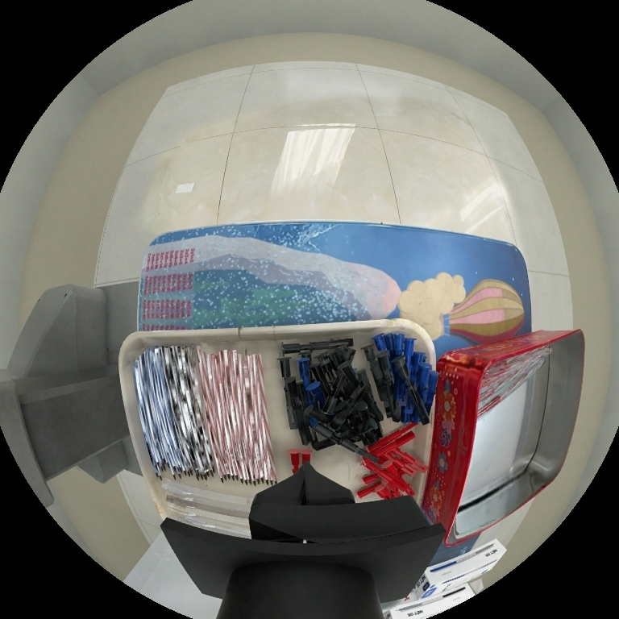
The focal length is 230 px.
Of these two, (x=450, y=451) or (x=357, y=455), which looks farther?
(x=357, y=455)

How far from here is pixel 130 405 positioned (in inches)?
6.02

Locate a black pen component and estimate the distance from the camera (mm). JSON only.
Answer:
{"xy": [301, 425], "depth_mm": 153}

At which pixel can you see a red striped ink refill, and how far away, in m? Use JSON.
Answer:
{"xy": [235, 456], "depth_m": 0.157}

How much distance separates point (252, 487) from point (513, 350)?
0.25 metres

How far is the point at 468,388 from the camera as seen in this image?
119mm

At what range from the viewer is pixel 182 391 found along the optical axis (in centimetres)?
16.1

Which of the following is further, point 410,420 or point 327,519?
point 410,420

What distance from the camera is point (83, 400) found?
197mm

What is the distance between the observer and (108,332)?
0.39m

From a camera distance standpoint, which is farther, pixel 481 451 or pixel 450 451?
pixel 481 451

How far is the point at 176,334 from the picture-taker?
0.15 m

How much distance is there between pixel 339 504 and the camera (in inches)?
2.77

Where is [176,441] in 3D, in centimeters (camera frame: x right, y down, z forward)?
(-12.0, 11.9, 15.7)

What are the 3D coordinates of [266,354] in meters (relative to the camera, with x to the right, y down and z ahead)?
(-0.032, 0.034, 0.167)

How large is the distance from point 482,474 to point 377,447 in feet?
0.52

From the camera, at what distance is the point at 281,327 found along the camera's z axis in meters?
0.15

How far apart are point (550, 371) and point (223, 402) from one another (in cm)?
36.3

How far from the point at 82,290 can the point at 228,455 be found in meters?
0.49

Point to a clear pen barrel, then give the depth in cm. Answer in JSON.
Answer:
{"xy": [203, 519], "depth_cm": 14.6}
